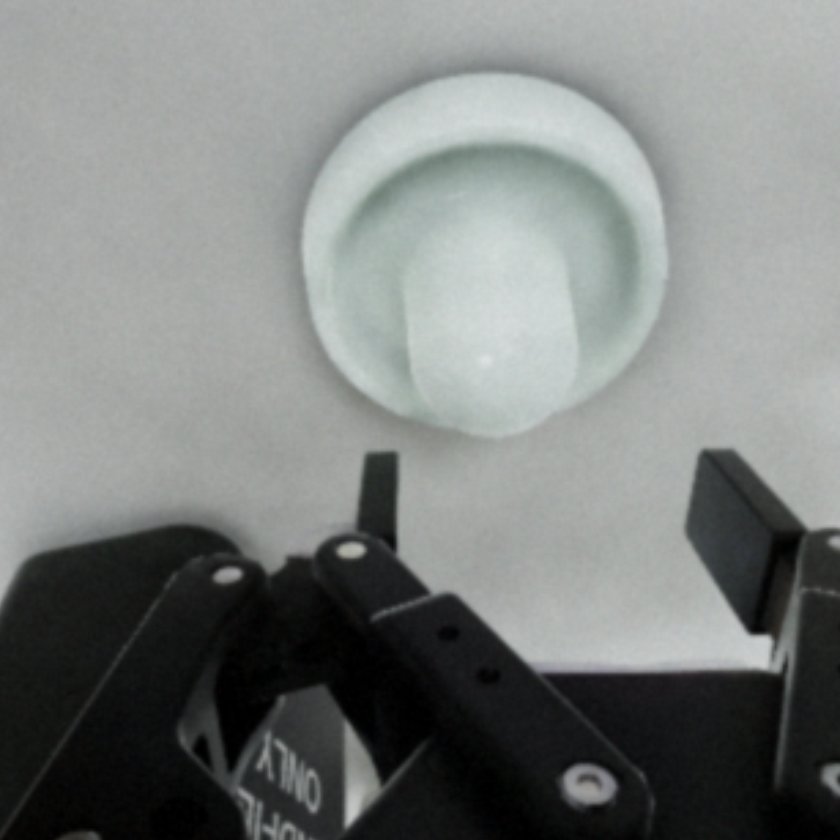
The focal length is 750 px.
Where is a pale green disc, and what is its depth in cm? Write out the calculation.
Location: (417, 220)
Edges: (303, 255), (667, 255)
Apparent size = 667 - 303 = 364 px
True size ~ 9.6 cm
Distance = focal length * true size / apparent size = 750 * 9.6 / 364 = 19.8 cm
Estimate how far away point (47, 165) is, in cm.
20.1
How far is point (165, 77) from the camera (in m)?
0.186
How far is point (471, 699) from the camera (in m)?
0.082
